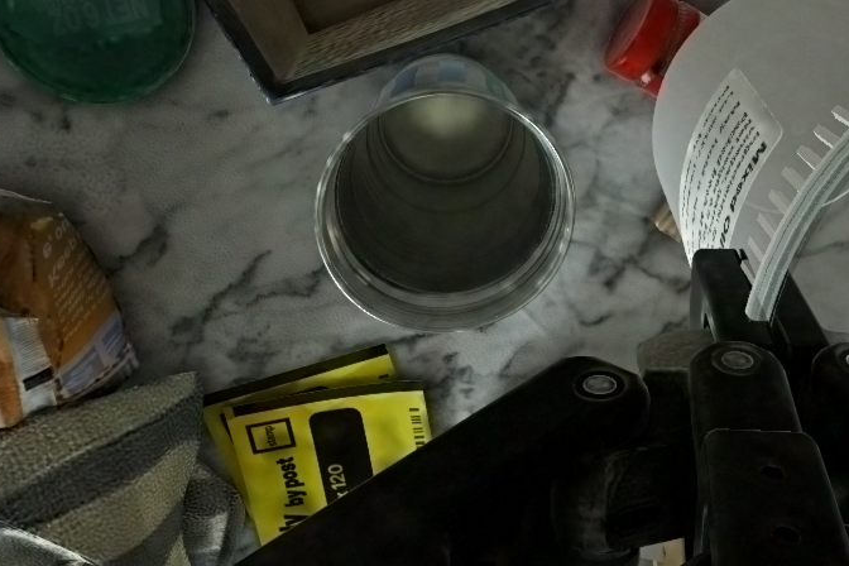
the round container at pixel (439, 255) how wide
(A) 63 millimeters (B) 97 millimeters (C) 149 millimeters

(B) 97 millimeters

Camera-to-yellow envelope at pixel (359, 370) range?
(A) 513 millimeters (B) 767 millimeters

(A) 513 millimeters

